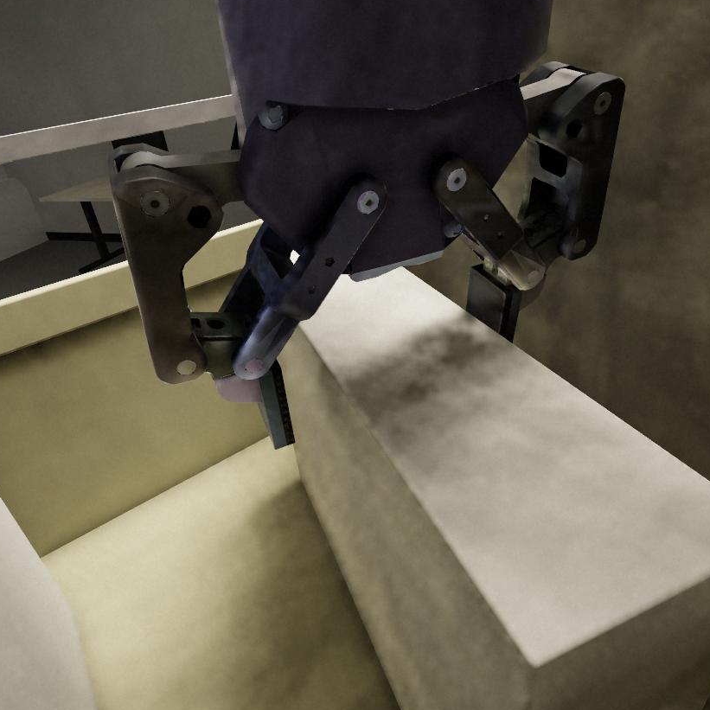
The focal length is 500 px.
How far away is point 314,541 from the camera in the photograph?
320 mm

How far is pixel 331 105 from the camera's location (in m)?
0.097

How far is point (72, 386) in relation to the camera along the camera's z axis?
0.298m

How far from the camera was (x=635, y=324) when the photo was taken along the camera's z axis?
211 millimetres

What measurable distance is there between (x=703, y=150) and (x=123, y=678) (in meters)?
0.342

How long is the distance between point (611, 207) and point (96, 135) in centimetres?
24.3

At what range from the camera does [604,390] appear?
0.777 ft

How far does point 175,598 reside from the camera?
29.6 cm

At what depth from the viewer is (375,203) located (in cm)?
12.5

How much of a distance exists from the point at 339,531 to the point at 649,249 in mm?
188

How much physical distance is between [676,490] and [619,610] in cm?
3.6

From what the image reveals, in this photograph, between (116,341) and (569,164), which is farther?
(116,341)

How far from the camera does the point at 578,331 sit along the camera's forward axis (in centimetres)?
23.4

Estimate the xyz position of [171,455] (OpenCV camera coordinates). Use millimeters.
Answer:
(-132, 71, 359)

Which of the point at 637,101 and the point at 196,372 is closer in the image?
the point at 196,372

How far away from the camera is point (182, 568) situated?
31.2 centimetres

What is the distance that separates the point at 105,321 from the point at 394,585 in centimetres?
22.5

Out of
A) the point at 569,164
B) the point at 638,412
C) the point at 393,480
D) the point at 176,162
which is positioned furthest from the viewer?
the point at 638,412

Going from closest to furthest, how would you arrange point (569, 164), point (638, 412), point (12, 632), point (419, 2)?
point (419, 2) < point (569, 164) < point (12, 632) < point (638, 412)

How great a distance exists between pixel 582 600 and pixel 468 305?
4.87 inches

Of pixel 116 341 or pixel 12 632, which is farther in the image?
pixel 116 341

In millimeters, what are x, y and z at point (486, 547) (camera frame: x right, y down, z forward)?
(28, 41, 110)

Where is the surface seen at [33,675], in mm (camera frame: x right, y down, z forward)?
(-115, 115, 181)
